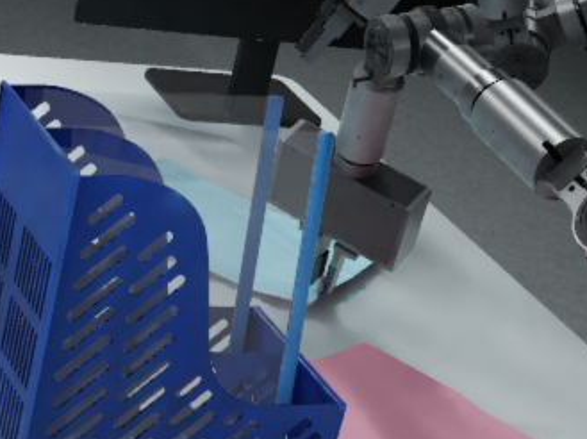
Question: Of the two, point <495, 147> and the blue document holder seen at <2, 382>, which one is farther back?
Answer: point <495, 147>

Question: How far are point <495, 147> and the blue slide bar seen at <320, 182> from each other?
Answer: 0.20 m

Question: is point <336, 200> nearer to camera compared to the blue slide bar seen at <320, 182>
Answer: no

Question: How far back from the lens is point <11, 272>?
Answer: 1.21 m

Question: How far back from the lens is point <484, 52>?
Answer: 1.54 m

Question: Could you figure out which of point <457, 68> and point <266, 54> is farther away?
Answer: point <266, 54>

Question: Depth to point <372, 422>, please.
Answer: 1.54 m

